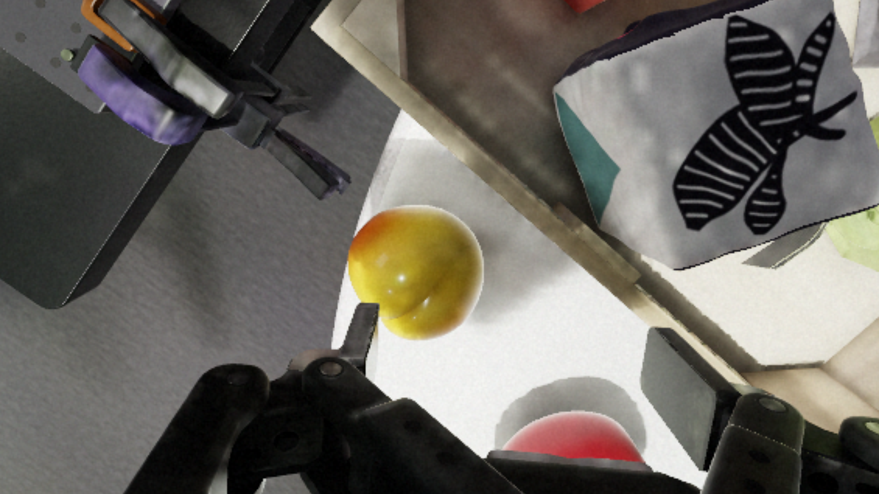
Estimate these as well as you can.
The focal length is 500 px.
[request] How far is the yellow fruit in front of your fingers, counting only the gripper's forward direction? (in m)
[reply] 0.036
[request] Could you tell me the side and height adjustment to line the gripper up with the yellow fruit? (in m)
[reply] left by 0.042 / up by 0.013
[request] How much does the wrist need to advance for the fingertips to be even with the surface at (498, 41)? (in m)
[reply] 0.088
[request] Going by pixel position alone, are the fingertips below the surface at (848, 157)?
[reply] yes
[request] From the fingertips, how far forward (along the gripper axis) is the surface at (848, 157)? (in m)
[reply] 0.009
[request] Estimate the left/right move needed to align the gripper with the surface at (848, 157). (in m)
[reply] right by 0.110
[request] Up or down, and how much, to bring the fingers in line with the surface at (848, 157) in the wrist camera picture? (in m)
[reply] up by 0.057
